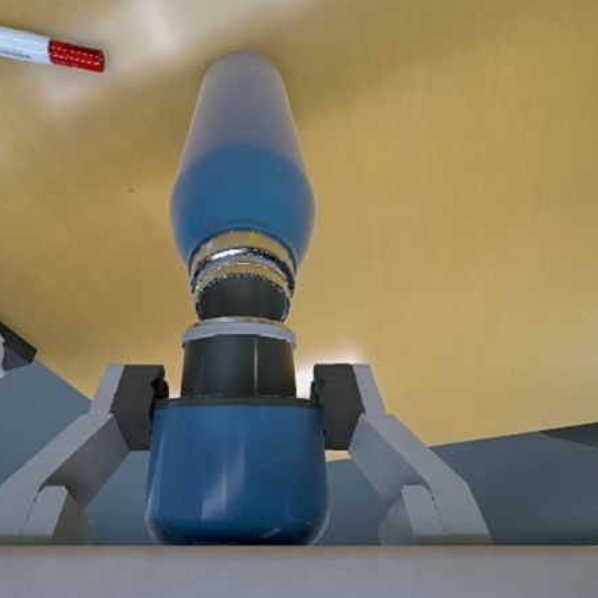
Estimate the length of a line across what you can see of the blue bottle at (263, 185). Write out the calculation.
True span ≈ 5.9 cm
Edge pixels: (173, 184), (312, 187)
Span in pixels = √((312 - 173)² + (187 - 184)²) = 139 px
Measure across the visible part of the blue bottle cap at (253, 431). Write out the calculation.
True span ≈ 3.9 cm
Edge pixels: (152, 431), (323, 431)
Span in pixels = 323 - 152 = 171 px
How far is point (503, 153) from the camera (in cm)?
33.0
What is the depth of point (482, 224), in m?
0.383
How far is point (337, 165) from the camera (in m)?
0.336
